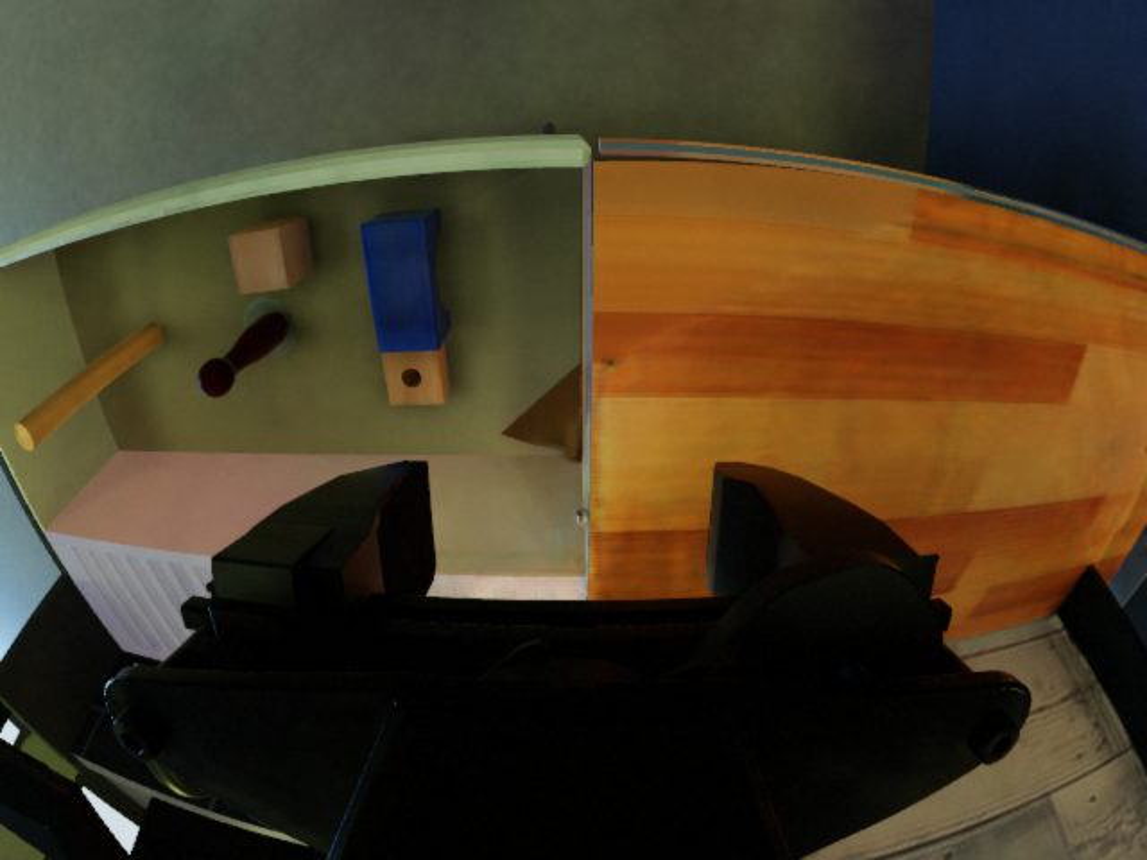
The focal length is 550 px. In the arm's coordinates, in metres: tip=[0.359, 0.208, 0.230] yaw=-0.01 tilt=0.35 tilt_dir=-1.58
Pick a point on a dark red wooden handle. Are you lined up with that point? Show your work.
Dark red wooden handle: at (266, 332)
Spot straight below the gripper: (570, 274)
Error right in the image ≈ -0.150 m
Error up in the image ≈ -0.014 m
Image right, in the arm's axes = (cos(yaw), sin(yaw)) = (cos(-0.01), sin(-0.01)) = (1.000, -0.010)
Image up, in the arm's axes = (-sin(yaw), cos(yaw)) = (0.010, 1.000)
Move = error right * image right + error up * image up = -0.150 * (1.000, -0.010) + (-0.014) * (0.010, 1.000) = (-0.150, -0.013) m
Goal = tip + move = (0.359, 0.208) + (-0.150, -0.013) = (0.209, 0.195) m
Distance to move = sqrt((-0.150)^2 + (-0.013)^2) = 0.151 m
Lined up (within 0.02 m)? 0.151 >= 0.02, so no
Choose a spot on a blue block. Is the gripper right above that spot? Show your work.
Blue block: at (411, 287)
Spot straight below the gripper: (570, 274)
Error right in the image ≈ -0.068 m
Error up in the image ≈ 0.005 m, ignoring height (the point only appears below the landing spot because of the viewpoint)
Image right, in the arm's axes = (cos(yaw), sin(yaw)) = (cos(-0.01), sin(-0.01)) = (1.000, -0.010)
Image up, in the arm's axes = (-sin(yaw), cos(yaw)) = (0.010, 1.000)
Move = error right * image right + error up * image up = -0.068 * (1.000, -0.010) + 0.005 * (0.010, 1.000) = (-0.068, 0.006) m
Goal = tip + move = (0.359, 0.208) + (-0.068, 0.006) = (0.291, 0.214) m
Distance to move = sqrt((-0.068)^2 + 0.006^2) = 0.068 m
Lined up (within 0.02 m)? 0.068 >= 0.02, so no
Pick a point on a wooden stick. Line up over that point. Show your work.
Wooden stick: at (29, 436)
Spot straight below the gripper: (570, 274)
Error right in the image ≈ -0.241 m
Error up in the image ≈ -0.015 m
Image right, in the arm's axes = (cos(yaw), sin(yaw)) = (cos(-0.01), sin(-0.01)) = (1.000, -0.010)
Image up, in the arm's axes = (-sin(yaw), cos(yaw)) = (0.010, 1.000)
Move = error right * image right + error up * image up = -0.241 * (1.000, -0.010) + (-0.015) * (0.010, 1.000) = (-0.241, -0.013) m
Goal = tip + move = (0.359, 0.208) + (-0.241, -0.013) = (0.118, 0.195) m
Distance to move = sqrt((-0.241)^2 + (-0.013)^2) = 0.241 m
Lined up before moving (within 0.02 m)? 0.241 >= 0.02, so no
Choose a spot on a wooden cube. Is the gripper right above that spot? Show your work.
Wooden cube: at (280, 244)
Spot straight below the gripper: (570, 274)
Error right in the image ≈ -0.128 m
Error up in the image ≈ 0.030 m
Image right, in the arm's axes = (cos(yaw), sin(yaw)) = (cos(-0.01), sin(-0.01)) = (1.000, -0.010)
Image up, in the arm's axes = (-sin(yaw), cos(yaw)) = (0.010, 1.000)
Move = error right * image right + error up * image up = -0.128 * (1.000, -0.010) + 0.030 * (0.010, 1.000) = (-0.128, 0.031) m
Goal = tip + move = (0.359, 0.208) + (-0.128, 0.031) = (0.231, 0.239) m
Distance to move = sqrt((-0.128)^2 + 0.031^2) = 0.132 m
Lined up (within 0.02 m)? 0.132 >= 0.02, so no
